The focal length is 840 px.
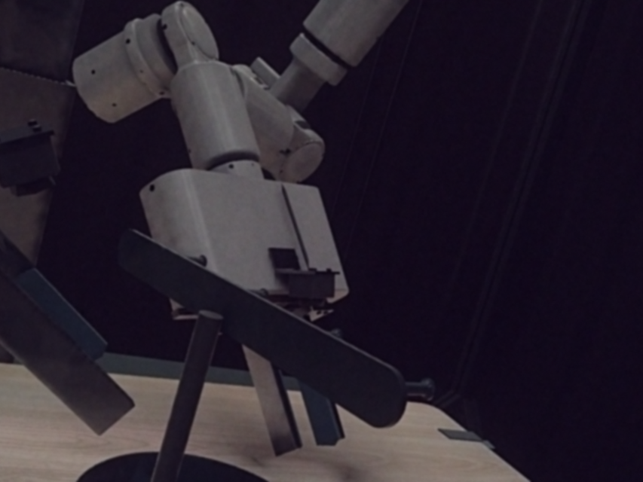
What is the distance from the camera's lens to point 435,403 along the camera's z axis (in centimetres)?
196.8

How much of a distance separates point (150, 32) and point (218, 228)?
18.5cm

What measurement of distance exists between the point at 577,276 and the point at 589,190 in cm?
22.4

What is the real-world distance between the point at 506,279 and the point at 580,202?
1.423 ft

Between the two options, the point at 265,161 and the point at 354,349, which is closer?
the point at 354,349

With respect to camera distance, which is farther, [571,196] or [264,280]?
[571,196]

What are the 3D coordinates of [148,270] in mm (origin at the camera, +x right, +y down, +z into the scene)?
(-94, 16, 457)

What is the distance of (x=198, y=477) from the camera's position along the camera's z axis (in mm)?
583

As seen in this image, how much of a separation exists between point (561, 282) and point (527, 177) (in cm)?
44.2

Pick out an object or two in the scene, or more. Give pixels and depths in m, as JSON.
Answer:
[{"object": "black stand", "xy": [277, 339], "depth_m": 0.359}]

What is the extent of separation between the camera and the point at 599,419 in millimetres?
2019

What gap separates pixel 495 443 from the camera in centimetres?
229.1

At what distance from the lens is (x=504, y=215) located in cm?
248.0

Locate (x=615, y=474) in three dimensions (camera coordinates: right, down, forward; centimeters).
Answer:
(67.6, 53.8, 194.6)

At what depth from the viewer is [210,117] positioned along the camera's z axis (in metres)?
0.613

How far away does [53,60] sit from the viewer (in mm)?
720

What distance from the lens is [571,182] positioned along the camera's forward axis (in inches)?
89.15
